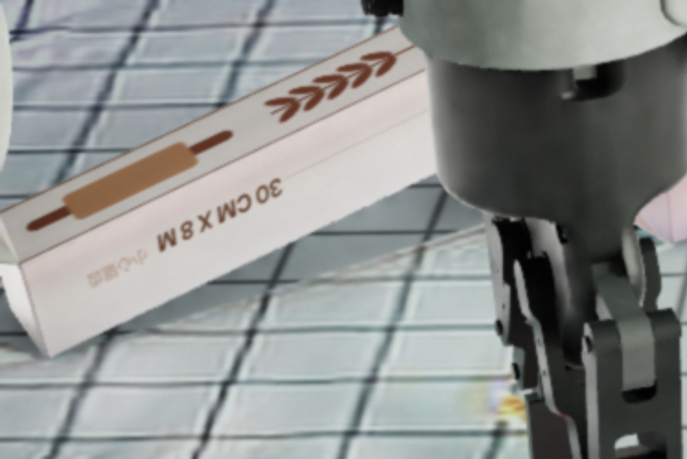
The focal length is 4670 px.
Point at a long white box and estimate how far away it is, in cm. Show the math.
Pixel: (183, 242)
Opposite edges: (189, 121), (255, 259)
Apparent size = sqrt((255 - 189)^2 + (259 - 121)^2) = 153 px
Physical size ≈ 5.5 cm
Depth = focal length * physical size / apparent size = 4670 * 5.5 / 153 = 167.9 cm
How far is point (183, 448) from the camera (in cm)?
150.0
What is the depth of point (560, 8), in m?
1.252
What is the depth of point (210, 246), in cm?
157.1
